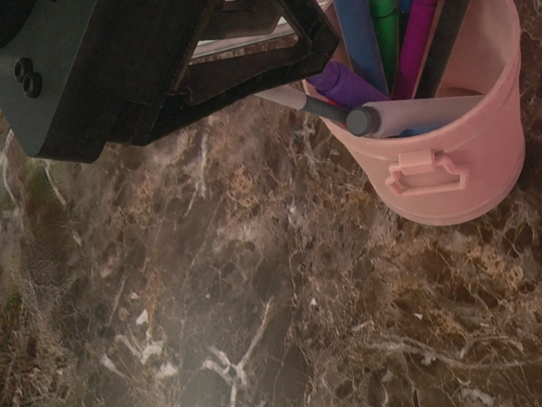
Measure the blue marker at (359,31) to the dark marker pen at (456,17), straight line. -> 43 mm.
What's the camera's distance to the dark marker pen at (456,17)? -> 259 mm.
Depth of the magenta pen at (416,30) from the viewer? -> 273 mm.
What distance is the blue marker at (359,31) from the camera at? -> 270 mm.
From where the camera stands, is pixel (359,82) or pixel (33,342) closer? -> Pixel (359,82).
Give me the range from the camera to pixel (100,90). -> 124 mm.
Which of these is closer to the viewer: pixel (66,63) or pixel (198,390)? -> Pixel (66,63).
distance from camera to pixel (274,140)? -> 396 mm.
